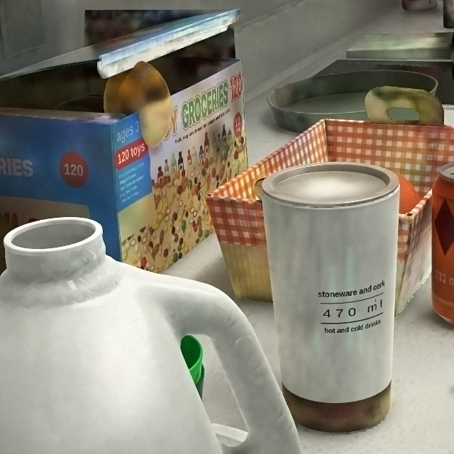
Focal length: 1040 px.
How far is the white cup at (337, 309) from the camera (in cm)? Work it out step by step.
Real size ≈ 7.8 cm
Edges: (273, 311), (394, 308)
Size in the image = √((394 − 273)² + (311 − 308)²) = 121 px
Depth = focal length × real size / size in the image = 1040 × 7.8 / 121 = 67.0 cm
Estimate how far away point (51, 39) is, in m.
1.144
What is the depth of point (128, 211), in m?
0.900
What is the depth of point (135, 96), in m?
0.895
